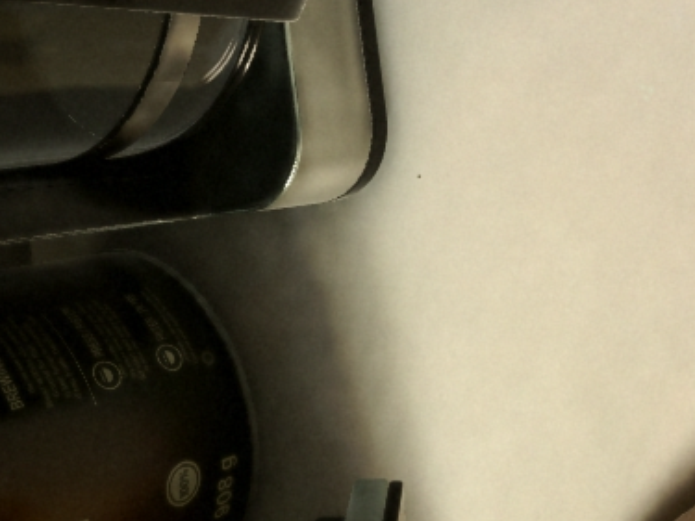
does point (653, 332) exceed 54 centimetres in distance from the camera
no
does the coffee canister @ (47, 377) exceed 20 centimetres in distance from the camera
yes
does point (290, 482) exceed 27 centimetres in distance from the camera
yes
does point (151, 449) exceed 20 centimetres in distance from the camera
yes
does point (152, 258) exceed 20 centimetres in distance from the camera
yes
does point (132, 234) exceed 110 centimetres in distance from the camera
no
